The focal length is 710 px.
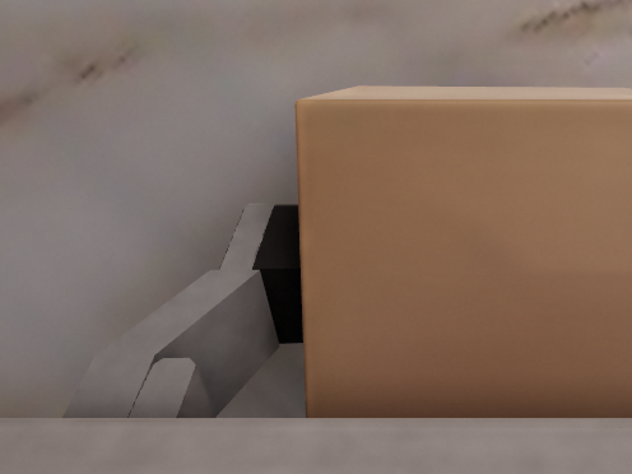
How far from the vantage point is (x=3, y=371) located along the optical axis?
0.700ft

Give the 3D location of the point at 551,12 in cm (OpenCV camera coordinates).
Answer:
(5.7, -5.5, 16.0)

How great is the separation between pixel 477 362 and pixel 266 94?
0.331 feet

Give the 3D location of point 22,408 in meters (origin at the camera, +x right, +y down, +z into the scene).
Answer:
(-0.073, 0.043, 0.215)

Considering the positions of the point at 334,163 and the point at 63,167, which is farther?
the point at 63,167

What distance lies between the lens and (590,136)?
3.60 inches

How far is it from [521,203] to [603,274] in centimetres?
1.6

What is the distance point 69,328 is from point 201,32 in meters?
0.08

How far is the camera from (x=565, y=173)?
0.09 metres

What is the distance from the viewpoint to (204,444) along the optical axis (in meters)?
0.08

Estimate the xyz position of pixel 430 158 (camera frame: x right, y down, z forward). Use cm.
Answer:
(1.6, -1.1, 9.7)

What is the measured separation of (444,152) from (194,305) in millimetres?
42

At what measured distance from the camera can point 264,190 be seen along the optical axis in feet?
0.61

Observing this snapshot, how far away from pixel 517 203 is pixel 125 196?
124 millimetres

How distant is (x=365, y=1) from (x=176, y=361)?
0.10 m

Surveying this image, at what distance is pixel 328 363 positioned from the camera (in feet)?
0.35

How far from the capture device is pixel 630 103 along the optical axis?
89 mm

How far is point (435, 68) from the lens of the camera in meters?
0.17

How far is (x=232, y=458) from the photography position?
0.08 meters
